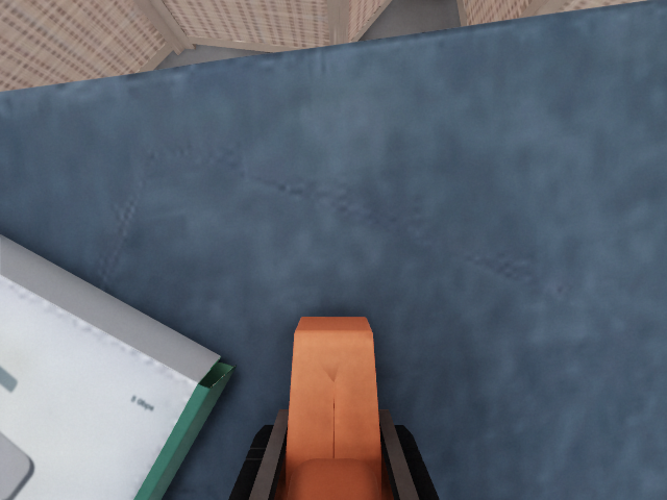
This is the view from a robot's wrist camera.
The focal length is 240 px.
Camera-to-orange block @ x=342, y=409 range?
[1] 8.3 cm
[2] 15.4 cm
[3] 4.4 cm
1

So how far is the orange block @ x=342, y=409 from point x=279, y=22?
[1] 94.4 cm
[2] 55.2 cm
1

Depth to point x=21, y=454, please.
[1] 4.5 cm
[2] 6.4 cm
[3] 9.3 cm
3

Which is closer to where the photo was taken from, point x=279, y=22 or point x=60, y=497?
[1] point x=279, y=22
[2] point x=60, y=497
2

